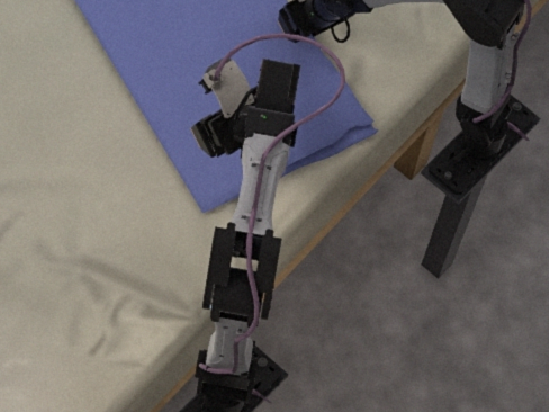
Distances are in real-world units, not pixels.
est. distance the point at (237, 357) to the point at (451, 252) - 0.90 m.
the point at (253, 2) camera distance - 3.17 m.
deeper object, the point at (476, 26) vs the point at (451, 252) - The point at (451, 252).
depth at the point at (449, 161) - 3.07 m.
